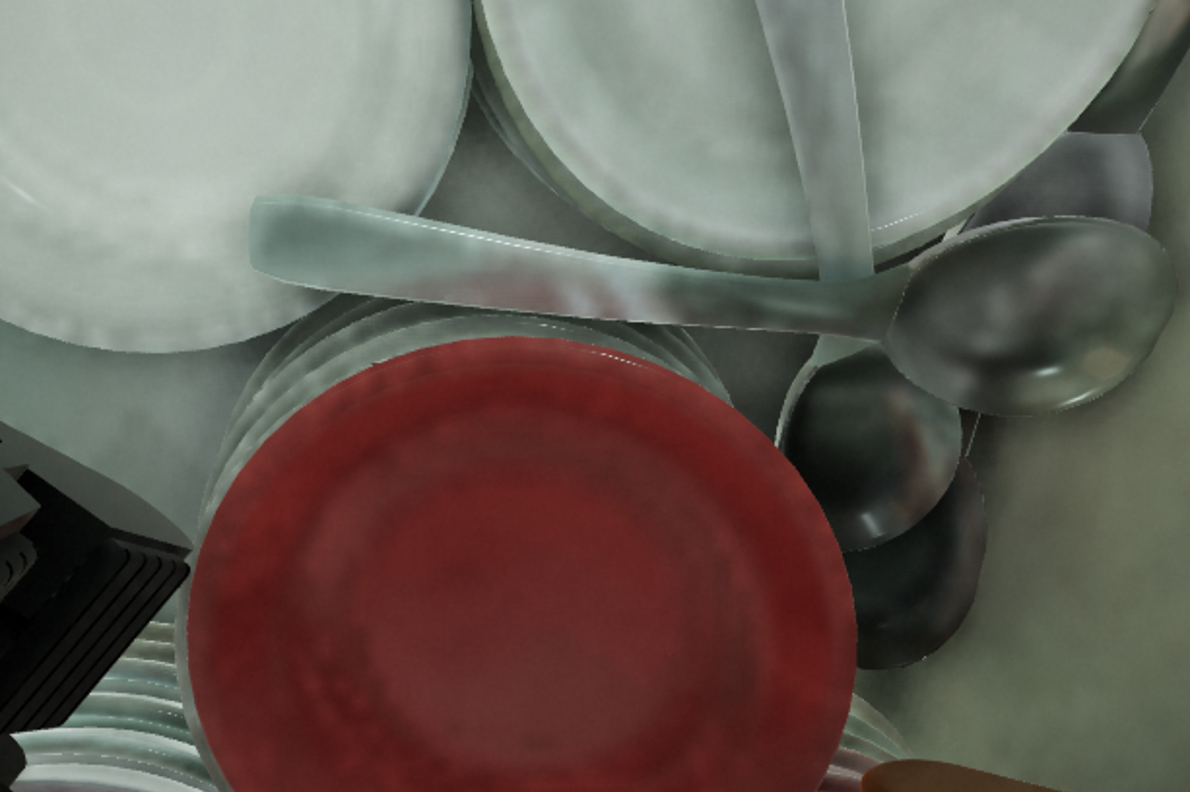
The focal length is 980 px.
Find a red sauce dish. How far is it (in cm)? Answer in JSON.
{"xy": [385, 662], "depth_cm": 15.6}
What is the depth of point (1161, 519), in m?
0.156
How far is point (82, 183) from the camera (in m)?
0.152
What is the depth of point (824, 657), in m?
0.138
